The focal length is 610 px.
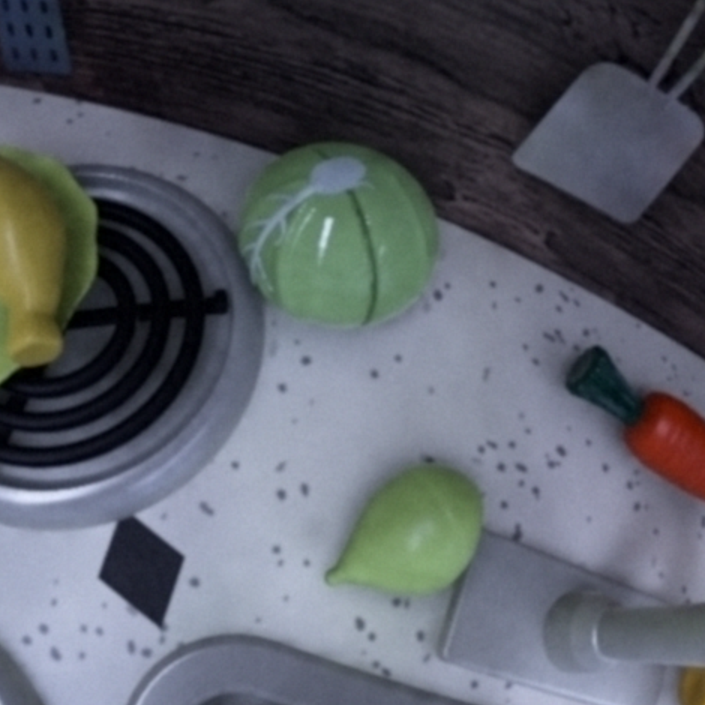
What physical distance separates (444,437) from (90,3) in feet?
0.667

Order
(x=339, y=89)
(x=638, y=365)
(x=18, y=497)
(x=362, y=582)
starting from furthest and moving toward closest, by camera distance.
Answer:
(x=638, y=365)
(x=339, y=89)
(x=362, y=582)
(x=18, y=497)

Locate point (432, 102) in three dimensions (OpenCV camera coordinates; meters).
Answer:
(0.029, -0.086, 0.196)

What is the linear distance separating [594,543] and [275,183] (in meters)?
0.168

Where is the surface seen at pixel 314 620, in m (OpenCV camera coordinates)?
(-0.011, 0.082, 0.173)

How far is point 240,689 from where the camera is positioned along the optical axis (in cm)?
15.6

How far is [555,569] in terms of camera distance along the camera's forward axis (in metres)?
0.192

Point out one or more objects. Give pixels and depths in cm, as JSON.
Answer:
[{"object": "spatula", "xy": [591, 141], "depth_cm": 16.6}, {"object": "carrot", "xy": [651, 431], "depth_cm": 20.5}, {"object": "green cabbage", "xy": [347, 251], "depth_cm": 17.4}]

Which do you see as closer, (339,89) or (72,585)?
(72,585)

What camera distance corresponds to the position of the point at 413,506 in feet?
0.581

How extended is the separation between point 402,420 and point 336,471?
30mm

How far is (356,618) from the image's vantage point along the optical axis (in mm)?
177

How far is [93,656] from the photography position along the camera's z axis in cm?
15.2

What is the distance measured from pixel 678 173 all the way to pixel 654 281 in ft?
0.195

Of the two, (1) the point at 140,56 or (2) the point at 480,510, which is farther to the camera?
(1) the point at 140,56

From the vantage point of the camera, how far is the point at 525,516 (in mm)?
205

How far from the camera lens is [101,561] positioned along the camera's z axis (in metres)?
0.164

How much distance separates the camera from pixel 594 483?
0.218 m
